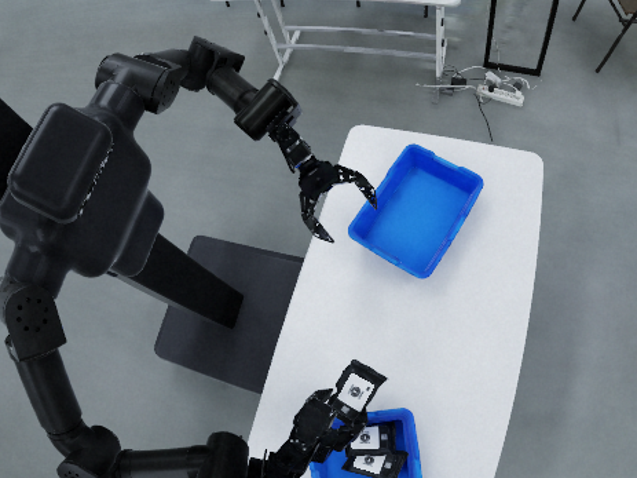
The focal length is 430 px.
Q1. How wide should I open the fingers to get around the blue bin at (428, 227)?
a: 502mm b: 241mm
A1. b: 241mm

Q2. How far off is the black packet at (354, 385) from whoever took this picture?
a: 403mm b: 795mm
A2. b: 795mm

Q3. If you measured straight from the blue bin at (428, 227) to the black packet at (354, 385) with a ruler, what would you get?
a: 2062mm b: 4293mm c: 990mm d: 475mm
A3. d: 475mm

